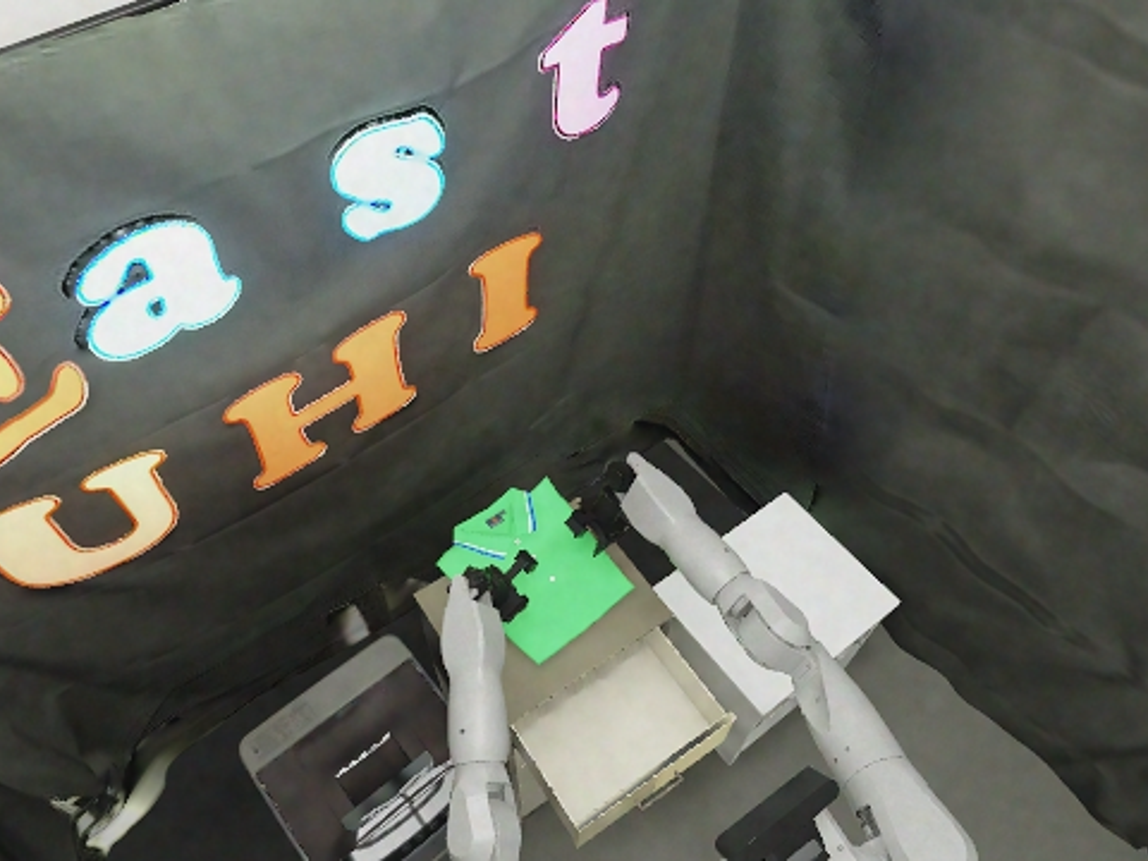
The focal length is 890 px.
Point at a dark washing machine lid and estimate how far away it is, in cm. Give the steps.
Pixel: (324, 807)
Edges: (330, 719), (400, 813)
Span in pixels = sqrt((400 - 330)**2 + (813 - 719)**2) = 117 px
Actual span ~ 25.9 cm
Distance from the camera = focal length * actual span / span in pixels = 890 * 25.9 / 117 = 197.0 cm
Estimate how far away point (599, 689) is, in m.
2.009
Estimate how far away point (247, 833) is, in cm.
255.2
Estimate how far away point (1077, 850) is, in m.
2.488
